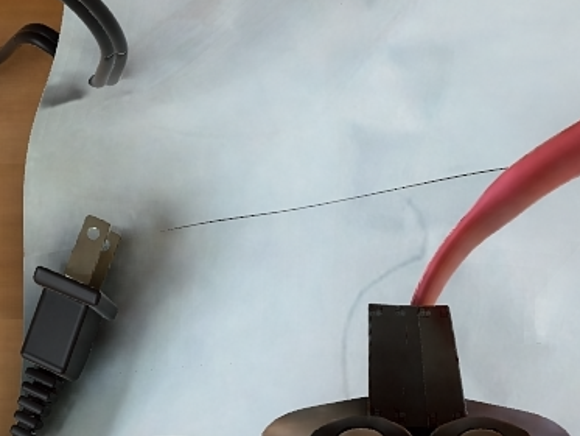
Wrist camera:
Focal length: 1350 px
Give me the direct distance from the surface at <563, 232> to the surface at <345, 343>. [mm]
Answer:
64
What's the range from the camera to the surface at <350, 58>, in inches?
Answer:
13
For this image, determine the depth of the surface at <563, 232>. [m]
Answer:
0.35
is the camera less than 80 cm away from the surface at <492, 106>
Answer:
Yes
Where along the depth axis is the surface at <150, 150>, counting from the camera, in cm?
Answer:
34
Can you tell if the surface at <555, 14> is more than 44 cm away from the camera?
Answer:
No
